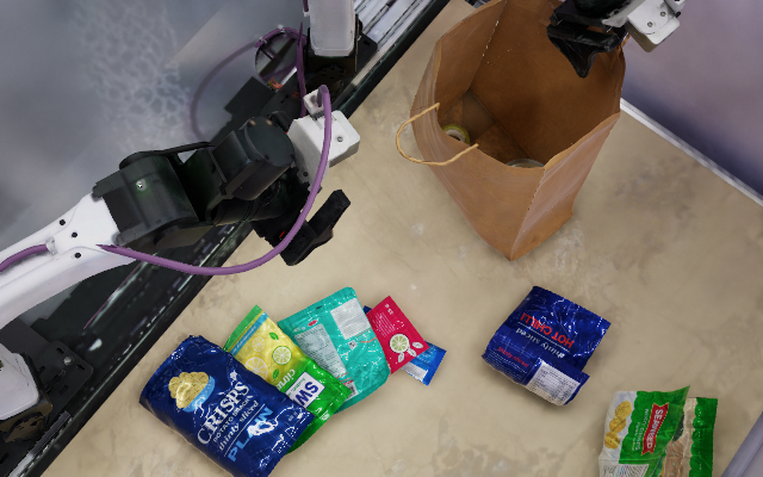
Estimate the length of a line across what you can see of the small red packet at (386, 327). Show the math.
Physical size ≈ 8.5 cm
Edges: (373, 308), (409, 361)
Size in the image = sqrt((409 - 373)^2 + (361 - 308)^2) = 64 px
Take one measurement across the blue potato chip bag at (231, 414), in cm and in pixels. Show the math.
Physical size ≈ 20.0 cm
Edges: (162, 362), (284, 454)
Size in the image = sqrt((284 - 162)^2 + (454 - 362)^2) = 153 px
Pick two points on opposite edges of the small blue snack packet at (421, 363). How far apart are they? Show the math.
Physical size ≈ 5.3 cm
Edges: (413, 377), (434, 344)
Size in the image = sqrt((434 - 413)^2 + (377 - 344)^2) = 39 px
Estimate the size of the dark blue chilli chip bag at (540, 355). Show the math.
Physical size ≈ 13.1 cm
Edges: (524, 386), (571, 301)
Size in the image = sqrt((571 - 524)^2 + (386 - 301)^2) = 97 px
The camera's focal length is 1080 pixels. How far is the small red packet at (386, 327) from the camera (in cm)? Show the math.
Depth = focal length * physical size / size in the image = 1080 * 8.5 / 64 = 143.4 cm
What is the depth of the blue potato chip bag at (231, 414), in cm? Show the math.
Depth = focal length * physical size / size in the image = 1080 * 20.0 / 153 = 141.2 cm
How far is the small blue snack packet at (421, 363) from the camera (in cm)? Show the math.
Depth = focal length * physical size / size in the image = 1080 * 5.3 / 39 = 146.8 cm
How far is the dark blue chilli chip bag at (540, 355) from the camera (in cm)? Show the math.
Depth = focal length * physical size / size in the image = 1080 * 13.1 / 97 = 145.9 cm
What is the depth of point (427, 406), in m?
1.43
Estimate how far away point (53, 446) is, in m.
1.40
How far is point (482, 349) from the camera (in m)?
1.46
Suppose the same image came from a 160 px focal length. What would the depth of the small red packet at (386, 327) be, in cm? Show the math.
Depth = focal length * physical size / size in the image = 160 * 8.5 / 64 = 21.2 cm
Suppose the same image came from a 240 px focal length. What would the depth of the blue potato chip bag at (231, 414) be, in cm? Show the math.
Depth = focal length * physical size / size in the image = 240 * 20.0 / 153 = 31.4 cm
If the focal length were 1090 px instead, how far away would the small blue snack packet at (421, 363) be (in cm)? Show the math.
Depth = focal length * physical size / size in the image = 1090 * 5.3 / 39 = 148.1 cm
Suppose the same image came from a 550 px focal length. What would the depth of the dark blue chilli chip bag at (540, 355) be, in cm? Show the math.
Depth = focal length * physical size / size in the image = 550 * 13.1 / 97 = 74.3 cm
